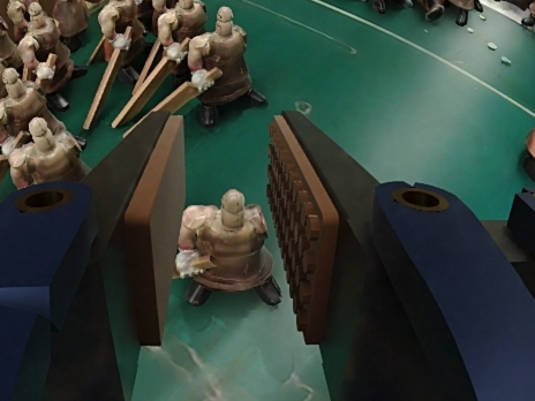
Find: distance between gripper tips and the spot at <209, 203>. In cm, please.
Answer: 10 cm.
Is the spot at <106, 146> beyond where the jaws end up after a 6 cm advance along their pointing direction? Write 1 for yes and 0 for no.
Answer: 1
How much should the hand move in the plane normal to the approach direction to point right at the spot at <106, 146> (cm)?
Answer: 6 cm to the left, 3 cm down.
